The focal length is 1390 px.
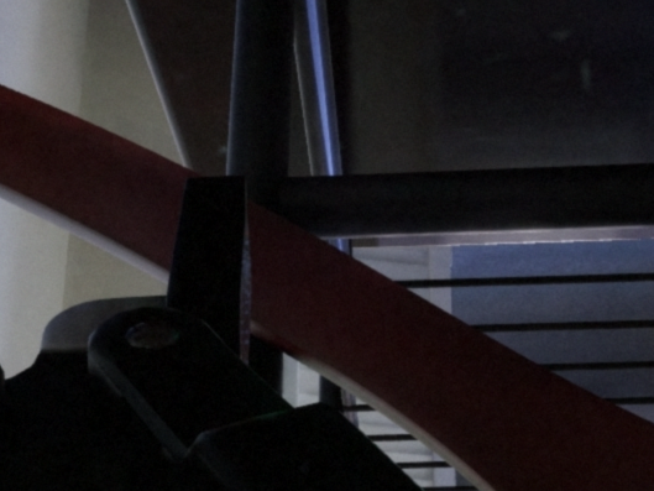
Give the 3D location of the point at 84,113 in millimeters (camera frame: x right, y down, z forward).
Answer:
(-266, -145, 1526)

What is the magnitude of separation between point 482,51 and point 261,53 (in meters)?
0.20

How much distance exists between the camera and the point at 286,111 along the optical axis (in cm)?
30.9

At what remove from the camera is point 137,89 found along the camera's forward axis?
1.53m

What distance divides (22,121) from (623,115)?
310 mm

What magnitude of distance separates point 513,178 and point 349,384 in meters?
0.06

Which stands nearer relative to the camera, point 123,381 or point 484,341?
point 123,381

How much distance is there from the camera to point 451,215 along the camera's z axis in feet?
0.96

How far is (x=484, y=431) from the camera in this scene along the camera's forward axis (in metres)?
0.26

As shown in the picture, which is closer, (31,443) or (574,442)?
(31,443)

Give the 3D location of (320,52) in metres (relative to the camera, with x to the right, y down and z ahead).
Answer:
(-0.002, -0.062, 0.454)

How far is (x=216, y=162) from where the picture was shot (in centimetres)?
57.0

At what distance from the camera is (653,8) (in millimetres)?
477

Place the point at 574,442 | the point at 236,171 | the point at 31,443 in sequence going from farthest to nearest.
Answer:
the point at 236,171 > the point at 574,442 > the point at 31,443

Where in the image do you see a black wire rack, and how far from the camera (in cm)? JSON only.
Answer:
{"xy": [366, 208], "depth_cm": 29.4}

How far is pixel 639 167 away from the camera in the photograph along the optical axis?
29.4 centimetres

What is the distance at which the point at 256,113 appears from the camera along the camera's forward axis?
0.30 metres

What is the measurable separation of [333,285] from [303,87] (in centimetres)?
20.7
